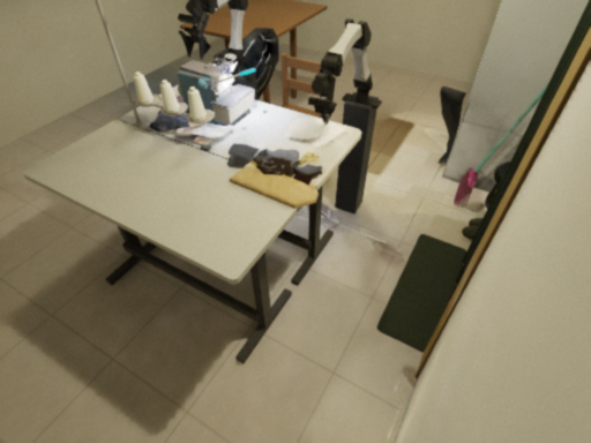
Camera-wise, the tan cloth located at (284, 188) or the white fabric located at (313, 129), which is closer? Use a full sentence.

Of the white fabric located at (313, 129) and the tan cloth located at (284, 188), the one nearer the lens is the tan cloth.

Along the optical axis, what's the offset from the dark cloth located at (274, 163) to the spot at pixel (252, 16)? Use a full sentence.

In this image, the spot at pixel (252, 16) is behind the dark cloth located at (274, 163) by roughly 1.29 m.

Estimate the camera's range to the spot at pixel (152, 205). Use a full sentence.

The spot at pixel (152, 205) appears at a camera distance of 1.38 m.

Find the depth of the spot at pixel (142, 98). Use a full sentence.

Looking through the camera, the spot at pixel (142, 98) is about 1.66 m away.

